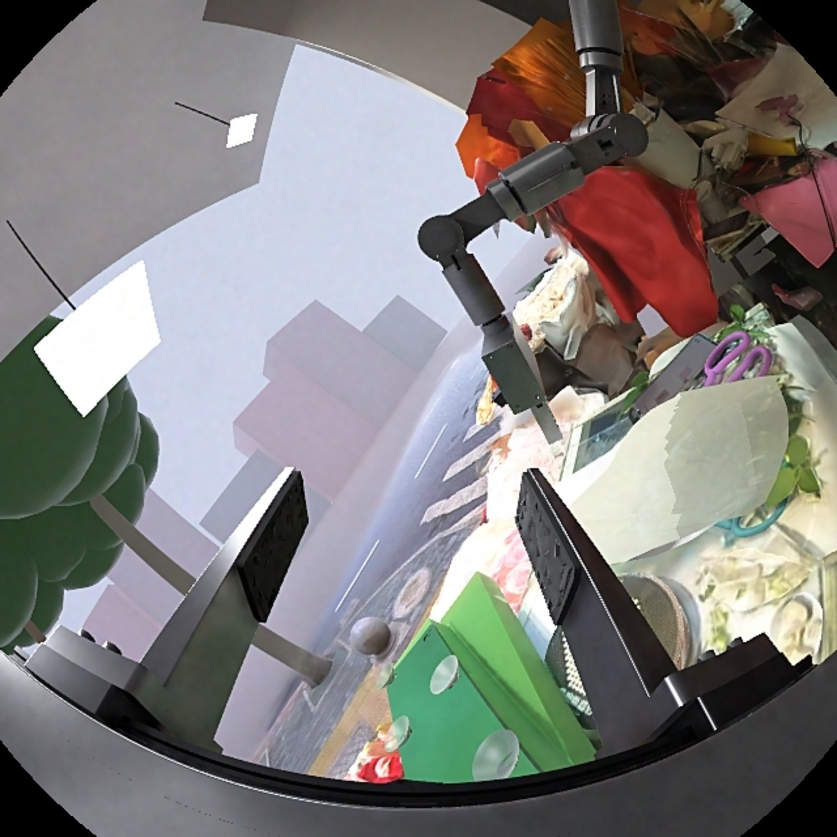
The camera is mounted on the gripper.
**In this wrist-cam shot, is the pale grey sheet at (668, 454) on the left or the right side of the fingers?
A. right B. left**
A

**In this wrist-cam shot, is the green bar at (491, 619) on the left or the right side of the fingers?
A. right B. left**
A

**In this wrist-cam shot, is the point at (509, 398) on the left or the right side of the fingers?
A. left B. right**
B

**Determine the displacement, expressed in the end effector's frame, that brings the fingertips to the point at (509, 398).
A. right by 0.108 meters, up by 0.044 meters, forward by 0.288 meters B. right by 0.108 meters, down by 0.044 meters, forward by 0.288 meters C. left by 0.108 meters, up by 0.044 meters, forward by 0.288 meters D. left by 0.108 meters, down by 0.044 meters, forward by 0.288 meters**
B

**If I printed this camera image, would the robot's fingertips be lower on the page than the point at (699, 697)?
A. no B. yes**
A

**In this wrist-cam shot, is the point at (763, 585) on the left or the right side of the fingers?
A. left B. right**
B

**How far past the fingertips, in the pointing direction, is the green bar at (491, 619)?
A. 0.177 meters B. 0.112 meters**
A

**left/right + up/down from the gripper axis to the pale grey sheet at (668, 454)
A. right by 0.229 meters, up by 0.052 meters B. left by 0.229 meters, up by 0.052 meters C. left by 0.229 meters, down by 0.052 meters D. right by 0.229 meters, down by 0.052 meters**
D

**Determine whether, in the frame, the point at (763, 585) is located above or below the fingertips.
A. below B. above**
A

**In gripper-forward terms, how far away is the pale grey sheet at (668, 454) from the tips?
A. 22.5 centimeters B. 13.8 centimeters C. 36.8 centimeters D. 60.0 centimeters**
B

